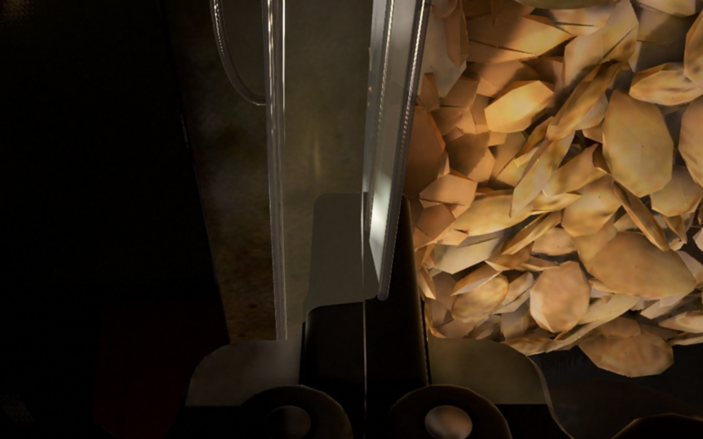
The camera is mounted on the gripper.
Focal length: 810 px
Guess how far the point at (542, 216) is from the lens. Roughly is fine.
15 centimetres
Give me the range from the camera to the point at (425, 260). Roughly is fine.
14 centimetres
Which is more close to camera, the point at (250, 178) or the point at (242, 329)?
the point at (250, 178)
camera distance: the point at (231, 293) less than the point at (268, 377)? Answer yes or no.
no
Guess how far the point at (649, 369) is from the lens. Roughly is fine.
19 centimetres
